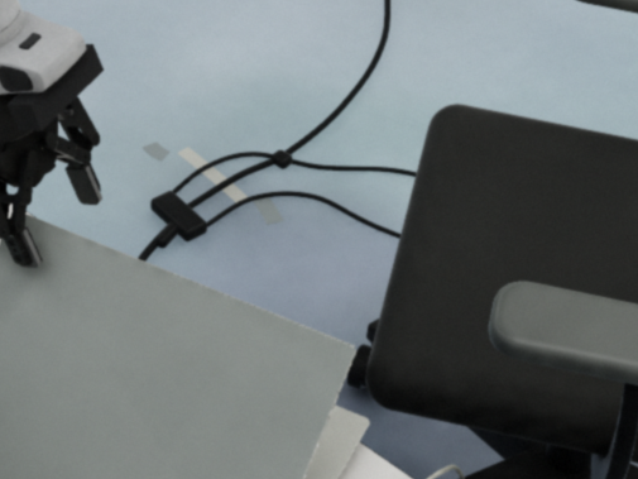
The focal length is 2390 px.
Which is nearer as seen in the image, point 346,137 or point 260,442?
point 260,442

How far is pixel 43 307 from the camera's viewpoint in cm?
200.8

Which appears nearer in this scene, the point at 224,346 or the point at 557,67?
the point at 224,346

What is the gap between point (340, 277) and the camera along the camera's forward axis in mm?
3332

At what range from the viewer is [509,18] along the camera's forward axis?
12.409ft

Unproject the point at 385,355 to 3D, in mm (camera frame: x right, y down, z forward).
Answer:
(71, 124, 2558)

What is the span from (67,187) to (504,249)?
92.2cm

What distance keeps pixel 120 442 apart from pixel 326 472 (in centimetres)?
18.4

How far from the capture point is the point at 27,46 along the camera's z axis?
6.247 feet

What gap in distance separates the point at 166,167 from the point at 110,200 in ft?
0.35

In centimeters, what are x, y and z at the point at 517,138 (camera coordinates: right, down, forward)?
(23.4, -11.9, 282.3)

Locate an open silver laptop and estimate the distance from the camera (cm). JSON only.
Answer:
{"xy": [101, 403], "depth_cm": 198.2}

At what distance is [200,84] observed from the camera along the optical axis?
359.7 centimetres

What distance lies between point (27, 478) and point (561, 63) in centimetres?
190.0

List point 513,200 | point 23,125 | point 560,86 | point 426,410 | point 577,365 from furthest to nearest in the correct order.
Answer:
1. point 560,86
2. point 513,200
3. point 426,410
4. point 577,365
5. point 23,125

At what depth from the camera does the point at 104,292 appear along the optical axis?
2.00 metres

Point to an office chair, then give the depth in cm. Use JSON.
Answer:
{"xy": [517, 221], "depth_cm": 272.0}

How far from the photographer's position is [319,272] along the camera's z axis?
333.5cm

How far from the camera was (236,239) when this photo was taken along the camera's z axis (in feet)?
11.04
